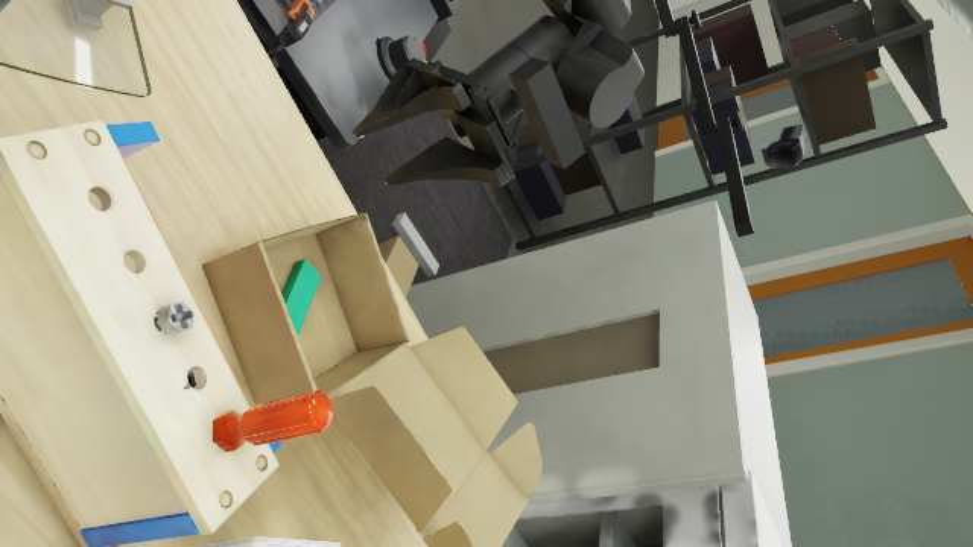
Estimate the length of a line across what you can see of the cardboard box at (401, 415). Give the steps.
Actual size ≈ 36.8 cm
Edges: (254, 243), (506, 537)
Size in pixels = sqrt((506 - 254)^2 + (537 - 243)^2) = 387 px
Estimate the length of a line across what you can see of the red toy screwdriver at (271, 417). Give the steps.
Actual size ≈ 2.5 cm
Edges: (268, 401), (277, 441)
Size in pixels = sqrt((277 - 268)^2 + (441 - 401)^2) = 41 px
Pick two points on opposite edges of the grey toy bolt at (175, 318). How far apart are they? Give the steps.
Actual size ≈ 2.3 cm
Edges: (155, 324), (194, 313)
Size in pixels = sqrt((194 - 155)^2 + (324 - 313)^2) = 41 px
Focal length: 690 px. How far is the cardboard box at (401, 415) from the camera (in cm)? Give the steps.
Distance = focal length * actual size / size in pixels = 690 * 36.8 / 387 = 65.6 cm
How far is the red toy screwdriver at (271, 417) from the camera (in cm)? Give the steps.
Distance = focal length * actual size / size in pixels = 690 * 2.5 / 41 = 42.1 cm
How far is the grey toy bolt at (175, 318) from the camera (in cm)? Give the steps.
Distance = focal length * actual size / size in pixels = 690 * 2.3 / 41 = 38.7 cm
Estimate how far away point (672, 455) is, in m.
1.325
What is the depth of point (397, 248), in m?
2.157
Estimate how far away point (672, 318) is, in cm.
161.7
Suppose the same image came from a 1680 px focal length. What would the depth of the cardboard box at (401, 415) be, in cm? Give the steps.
Distance = focal length * actual size / size in pixels = 1680 * 36.8 / 387 = 159.8 cm
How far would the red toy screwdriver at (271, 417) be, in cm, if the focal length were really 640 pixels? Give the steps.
Distance = focal length * actual size / size in pixels = 640 * 2.5 / 41 = 39.0 cm
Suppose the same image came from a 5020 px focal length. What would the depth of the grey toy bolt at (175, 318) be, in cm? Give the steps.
Distance = focal length * actual size / size in pixels = 5020 * 2.3 / 41 = 281.6 cm
